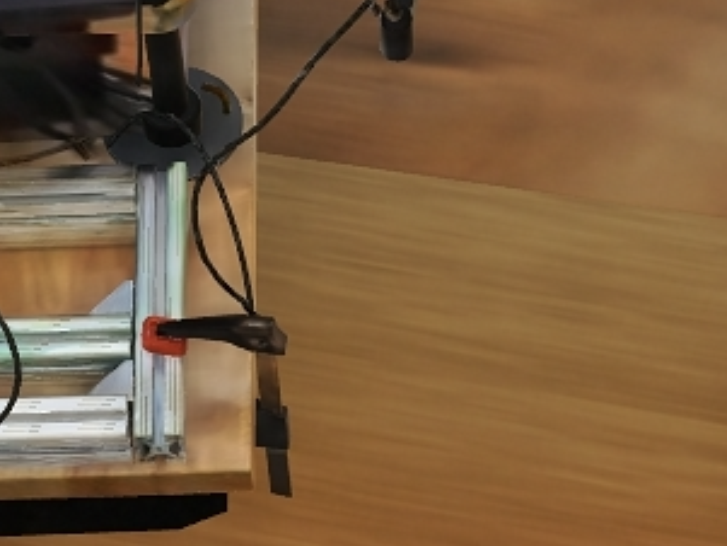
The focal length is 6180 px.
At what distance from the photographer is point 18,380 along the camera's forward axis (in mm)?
4109

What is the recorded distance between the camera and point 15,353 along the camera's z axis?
410.2 cm

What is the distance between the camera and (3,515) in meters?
4.734

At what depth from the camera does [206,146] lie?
190.35 inches

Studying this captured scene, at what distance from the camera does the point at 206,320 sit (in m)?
4.667

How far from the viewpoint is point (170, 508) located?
4.727m

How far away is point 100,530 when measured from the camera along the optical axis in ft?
15.587

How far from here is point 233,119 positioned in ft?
15.906

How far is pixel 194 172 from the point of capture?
4.821 m
